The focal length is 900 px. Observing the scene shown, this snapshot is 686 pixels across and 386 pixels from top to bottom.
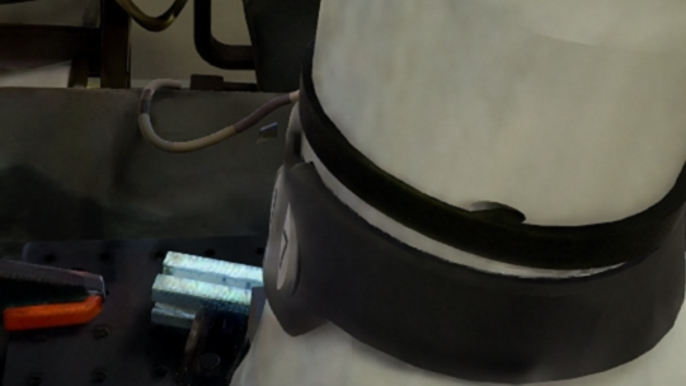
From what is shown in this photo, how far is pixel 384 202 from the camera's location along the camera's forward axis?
223 mm

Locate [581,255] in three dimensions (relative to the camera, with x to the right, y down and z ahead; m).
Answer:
(0.058, 0.016, 0.217)

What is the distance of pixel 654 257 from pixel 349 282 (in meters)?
0.082

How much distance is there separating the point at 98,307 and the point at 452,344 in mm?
250

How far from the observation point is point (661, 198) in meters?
0.229

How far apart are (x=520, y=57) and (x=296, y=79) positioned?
115.8cm

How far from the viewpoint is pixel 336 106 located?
0.750ft

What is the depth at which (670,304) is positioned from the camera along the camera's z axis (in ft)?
0.841

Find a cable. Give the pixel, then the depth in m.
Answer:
(254, 117), 0.529 m

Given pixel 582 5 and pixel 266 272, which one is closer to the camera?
pixel 582 5

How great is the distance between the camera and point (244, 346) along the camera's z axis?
0.428 metres

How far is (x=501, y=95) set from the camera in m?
0.193

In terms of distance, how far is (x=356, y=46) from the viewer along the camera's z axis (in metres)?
0.214

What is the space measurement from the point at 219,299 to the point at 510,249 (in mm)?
234

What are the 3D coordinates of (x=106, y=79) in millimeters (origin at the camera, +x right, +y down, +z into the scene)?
(-303, -148, 1206)

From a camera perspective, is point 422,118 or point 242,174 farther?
point 242,174

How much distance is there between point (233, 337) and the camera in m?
0.434
